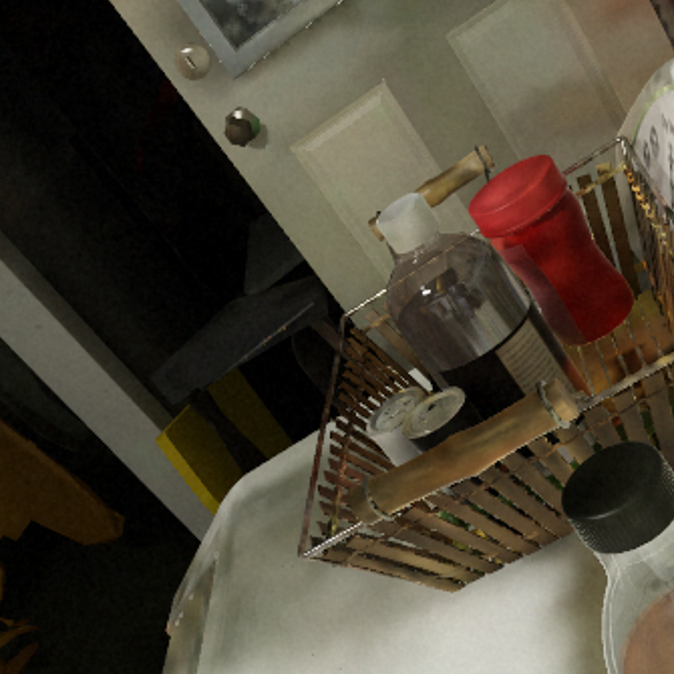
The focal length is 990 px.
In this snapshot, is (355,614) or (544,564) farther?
(355,614)

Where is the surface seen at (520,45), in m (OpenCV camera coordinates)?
(0.341, -0.534, 1.877)

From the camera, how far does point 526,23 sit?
6.105 ft

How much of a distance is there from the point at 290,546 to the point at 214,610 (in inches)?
3.05

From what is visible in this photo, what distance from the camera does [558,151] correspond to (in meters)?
1.953

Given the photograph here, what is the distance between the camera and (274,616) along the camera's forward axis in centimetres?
69.8

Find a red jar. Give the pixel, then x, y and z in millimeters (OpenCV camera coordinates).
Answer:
(574, 306), at (164, -21, 678)

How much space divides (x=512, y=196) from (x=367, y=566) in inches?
10.32

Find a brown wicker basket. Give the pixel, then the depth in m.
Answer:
(481,443), 0.410 m

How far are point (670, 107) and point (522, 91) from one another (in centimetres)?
133.8

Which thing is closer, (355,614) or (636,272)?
(355,614)

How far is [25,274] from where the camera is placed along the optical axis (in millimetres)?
2004

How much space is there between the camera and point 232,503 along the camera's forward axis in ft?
2.960

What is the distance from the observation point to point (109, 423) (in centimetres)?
209.5

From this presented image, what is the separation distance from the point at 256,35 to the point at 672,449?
5.089 ft

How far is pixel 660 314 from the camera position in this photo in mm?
682

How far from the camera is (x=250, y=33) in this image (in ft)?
6.261

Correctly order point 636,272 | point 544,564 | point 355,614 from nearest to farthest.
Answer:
1. point 544,564
2. point 355,614
3. point 636,272

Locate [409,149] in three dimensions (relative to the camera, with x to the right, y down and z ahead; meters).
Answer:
(0.144, -0.359, 1.973)
